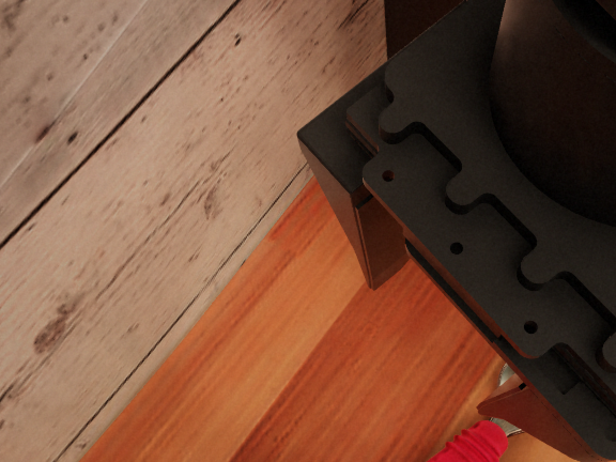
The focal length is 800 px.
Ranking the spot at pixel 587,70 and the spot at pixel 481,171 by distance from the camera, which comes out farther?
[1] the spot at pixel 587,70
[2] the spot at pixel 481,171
2
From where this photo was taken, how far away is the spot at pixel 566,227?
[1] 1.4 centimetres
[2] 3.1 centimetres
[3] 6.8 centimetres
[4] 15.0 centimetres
4
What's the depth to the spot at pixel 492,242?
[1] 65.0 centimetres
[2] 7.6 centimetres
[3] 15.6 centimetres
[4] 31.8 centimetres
3
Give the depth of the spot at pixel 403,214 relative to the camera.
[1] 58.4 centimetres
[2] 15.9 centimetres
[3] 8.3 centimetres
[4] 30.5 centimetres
2
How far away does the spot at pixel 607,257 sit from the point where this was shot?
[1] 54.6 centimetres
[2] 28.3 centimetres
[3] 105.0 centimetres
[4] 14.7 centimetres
4
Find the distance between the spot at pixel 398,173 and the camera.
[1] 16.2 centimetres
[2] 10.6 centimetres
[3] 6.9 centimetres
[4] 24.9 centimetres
1
